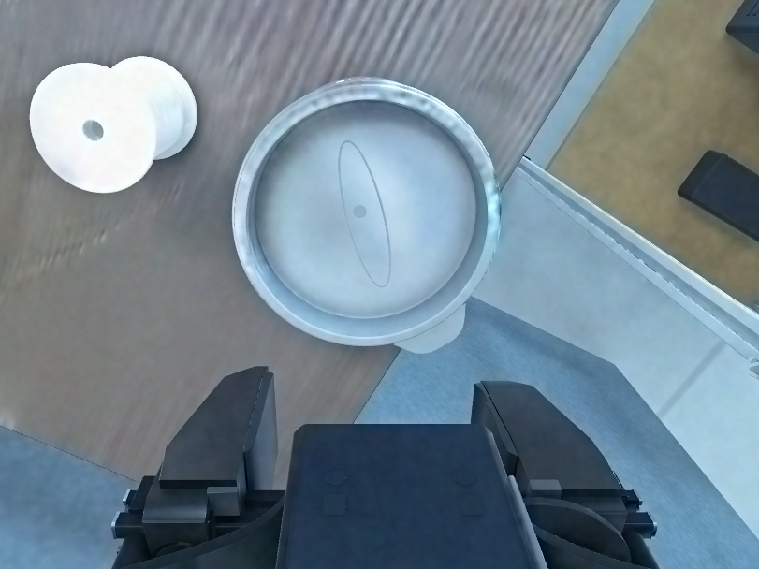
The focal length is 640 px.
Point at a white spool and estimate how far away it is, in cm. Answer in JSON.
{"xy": [84, 145], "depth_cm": 15.7}
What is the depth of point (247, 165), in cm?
15.3
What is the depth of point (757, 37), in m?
0.644
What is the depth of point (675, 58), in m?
0.698
